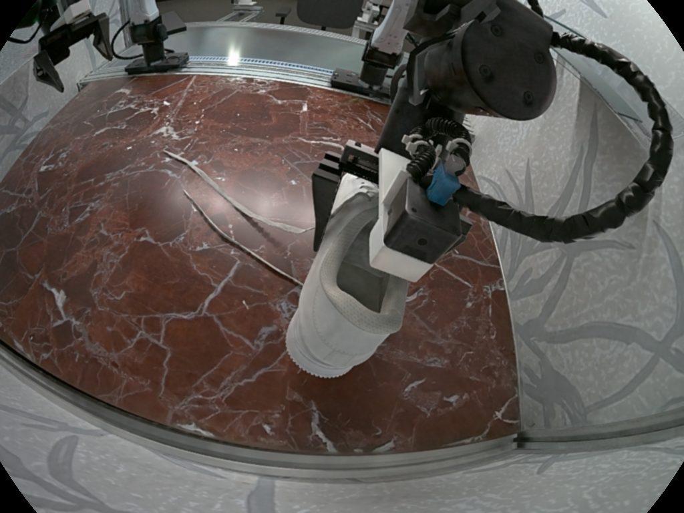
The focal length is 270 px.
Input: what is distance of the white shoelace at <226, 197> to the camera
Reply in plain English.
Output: I'd estimate 362 millimeters.
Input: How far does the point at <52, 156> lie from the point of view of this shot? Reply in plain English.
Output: 318 millimeters or so.
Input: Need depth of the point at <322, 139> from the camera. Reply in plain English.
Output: Maybe 475 millimeters.
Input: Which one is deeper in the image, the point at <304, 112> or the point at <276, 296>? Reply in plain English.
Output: The more distant is the point at <304, 112>.
